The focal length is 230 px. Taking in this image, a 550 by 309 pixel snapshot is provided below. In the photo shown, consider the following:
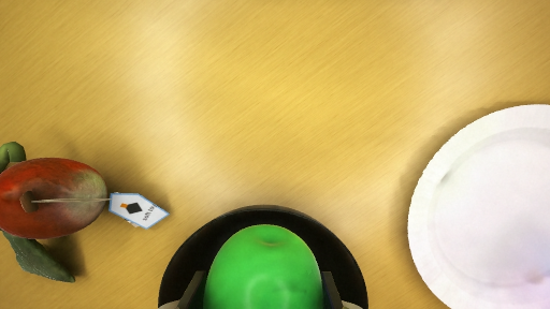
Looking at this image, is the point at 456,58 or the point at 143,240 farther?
the point at 143,240

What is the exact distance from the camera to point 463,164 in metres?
0.238

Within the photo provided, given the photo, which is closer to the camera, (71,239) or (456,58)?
(456,58)

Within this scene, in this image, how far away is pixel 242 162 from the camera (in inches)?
9.54

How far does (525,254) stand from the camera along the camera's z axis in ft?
0.817

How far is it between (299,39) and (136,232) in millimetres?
264

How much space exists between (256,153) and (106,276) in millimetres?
216

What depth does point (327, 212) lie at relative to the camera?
0.812ft

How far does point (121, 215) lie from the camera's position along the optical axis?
229 mm

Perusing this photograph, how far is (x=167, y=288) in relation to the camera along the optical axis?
0.639 ft

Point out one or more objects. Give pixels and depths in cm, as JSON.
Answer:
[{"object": "red plush vegetable", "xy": [64, 209], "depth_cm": 18.2}]

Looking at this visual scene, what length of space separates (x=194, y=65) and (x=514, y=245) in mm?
382

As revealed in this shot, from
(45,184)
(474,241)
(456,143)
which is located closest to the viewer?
(45,184)

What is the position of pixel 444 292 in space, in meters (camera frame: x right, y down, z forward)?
(0.173, 0.141, 0.238)

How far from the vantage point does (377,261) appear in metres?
0.253

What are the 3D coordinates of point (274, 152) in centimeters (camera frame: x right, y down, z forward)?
(-0.1, -0.2, 24.1)

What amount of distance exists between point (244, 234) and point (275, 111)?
130 mm

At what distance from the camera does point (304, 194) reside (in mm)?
246
